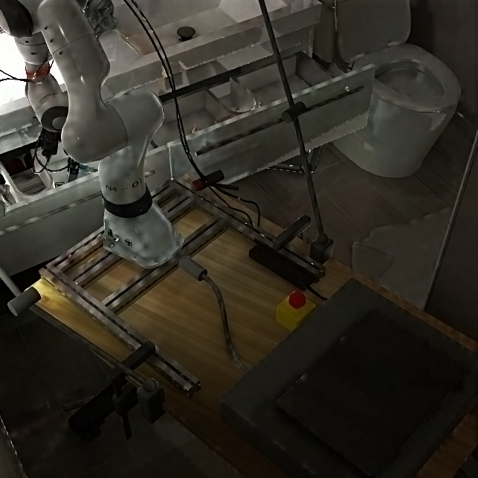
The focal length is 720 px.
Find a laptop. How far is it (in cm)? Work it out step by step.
Pixel: (378, 383)
Edges: (329, 350), (417, 428)
Size in pixels = √((417 − 329)² + (428 − 350)²) = 118 px
Actual size ≈ 24.1 cm
Depth = focal length × actual size / size in pixels = 720 × 24.1 / 118 = 147.1 cm
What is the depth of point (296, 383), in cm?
149.1
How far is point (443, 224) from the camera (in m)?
2.916
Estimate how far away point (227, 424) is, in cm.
154.9
